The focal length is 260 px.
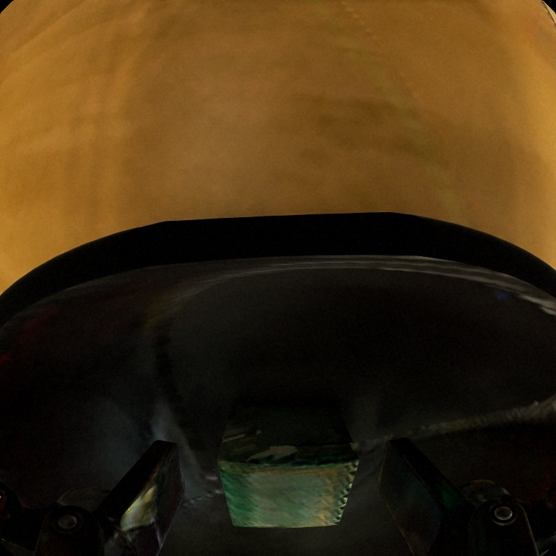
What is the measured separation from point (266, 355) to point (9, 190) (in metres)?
0.140

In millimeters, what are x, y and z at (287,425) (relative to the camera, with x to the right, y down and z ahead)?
(3, 45, 73)

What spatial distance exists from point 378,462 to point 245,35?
0.588 feet

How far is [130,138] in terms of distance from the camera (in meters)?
0.073

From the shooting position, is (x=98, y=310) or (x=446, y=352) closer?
(x=98, y=310)

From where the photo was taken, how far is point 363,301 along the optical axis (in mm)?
56

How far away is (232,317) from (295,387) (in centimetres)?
3.7

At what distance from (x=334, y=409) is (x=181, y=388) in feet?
0.173

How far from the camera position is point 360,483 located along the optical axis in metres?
0.094

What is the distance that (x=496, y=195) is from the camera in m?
0.077

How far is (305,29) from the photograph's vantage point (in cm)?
6.6

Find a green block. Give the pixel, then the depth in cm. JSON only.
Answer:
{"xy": [297, 451], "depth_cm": 6.1}

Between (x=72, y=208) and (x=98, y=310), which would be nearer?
(x=98, y=310)

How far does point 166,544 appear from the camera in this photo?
68 millimetres

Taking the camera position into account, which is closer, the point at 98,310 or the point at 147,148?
the point at 98,310

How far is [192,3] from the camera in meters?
0.061

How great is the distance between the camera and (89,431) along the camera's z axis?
6.3 cm

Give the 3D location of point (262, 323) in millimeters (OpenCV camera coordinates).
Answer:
(-4, 12, 70)
